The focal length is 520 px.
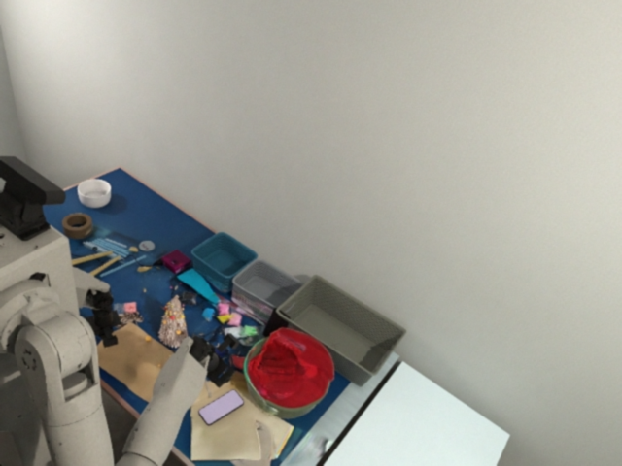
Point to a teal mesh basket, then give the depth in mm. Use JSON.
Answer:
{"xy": [214, 264], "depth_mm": 2243}

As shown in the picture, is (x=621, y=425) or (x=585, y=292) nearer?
(x=585, y=292)

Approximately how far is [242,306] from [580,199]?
1263mm

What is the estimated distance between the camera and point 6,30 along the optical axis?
9.125 feet

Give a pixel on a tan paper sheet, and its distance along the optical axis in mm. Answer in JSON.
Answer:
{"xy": [240, 443], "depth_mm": 1664}

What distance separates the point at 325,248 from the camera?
2.08 metres

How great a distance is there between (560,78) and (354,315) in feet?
3.72

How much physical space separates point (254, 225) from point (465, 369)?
1042 mm

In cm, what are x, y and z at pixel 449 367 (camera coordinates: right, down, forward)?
(52.4, 50.9, 197.1)

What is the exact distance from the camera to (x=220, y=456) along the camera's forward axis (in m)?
1.62

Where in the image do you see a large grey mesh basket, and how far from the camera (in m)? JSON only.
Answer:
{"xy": [329, 313], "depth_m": 2.122}

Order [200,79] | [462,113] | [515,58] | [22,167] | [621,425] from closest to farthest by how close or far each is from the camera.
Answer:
[22,167]
[515,58]
[462,113]
[621,425]
[200,79]

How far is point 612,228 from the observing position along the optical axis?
139.7 centimetres

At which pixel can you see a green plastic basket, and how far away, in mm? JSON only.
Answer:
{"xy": [282, 361], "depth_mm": 1802}

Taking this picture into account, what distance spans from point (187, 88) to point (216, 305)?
89.5 cm

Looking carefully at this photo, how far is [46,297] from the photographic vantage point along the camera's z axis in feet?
3.41

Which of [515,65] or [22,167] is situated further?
[515,65]

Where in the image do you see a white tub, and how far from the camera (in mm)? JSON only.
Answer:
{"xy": [92, 191], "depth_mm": 2451}

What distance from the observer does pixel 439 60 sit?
1.47 meters

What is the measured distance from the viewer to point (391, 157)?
171.0 cm

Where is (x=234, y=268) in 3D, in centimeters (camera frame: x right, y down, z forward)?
(-32.9, 15.3, 224.8)

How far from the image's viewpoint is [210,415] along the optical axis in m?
1.71
